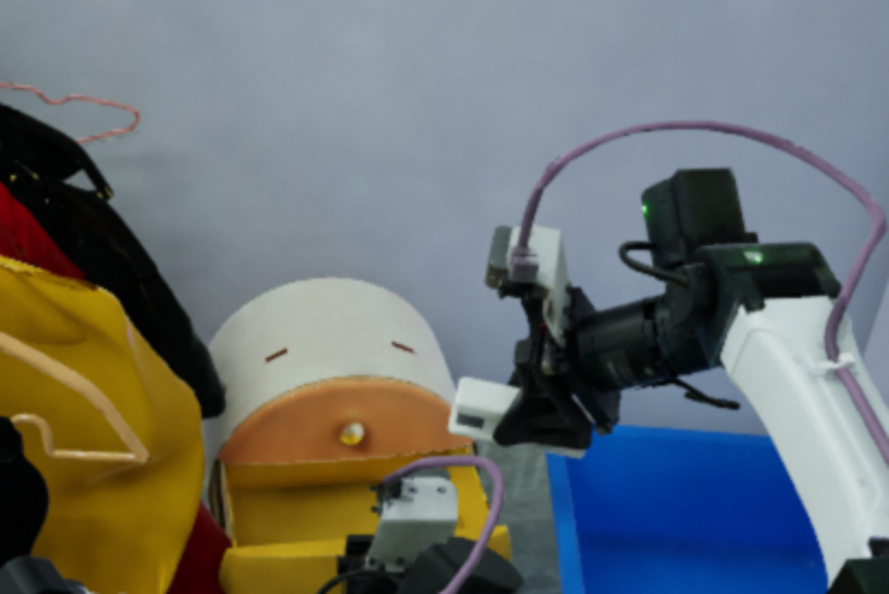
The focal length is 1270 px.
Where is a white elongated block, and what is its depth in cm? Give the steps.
Pixel: (467, 413)
Opposite edges: (476, 437), (489, 381)
Size in pixels = sqrt((489 - 476)^2 + (437 - 381)^2) = 57 px
Actual size ≈ 4.6 cm
Depth = focal length * actual size / size in pixels = 1270 * 4.6 / 57 = 102.5 cm
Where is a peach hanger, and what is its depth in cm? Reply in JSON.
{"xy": [20, 347], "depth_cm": 72.2}
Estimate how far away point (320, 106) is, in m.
1.18
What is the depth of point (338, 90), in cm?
116.8
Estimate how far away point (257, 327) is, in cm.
115.5
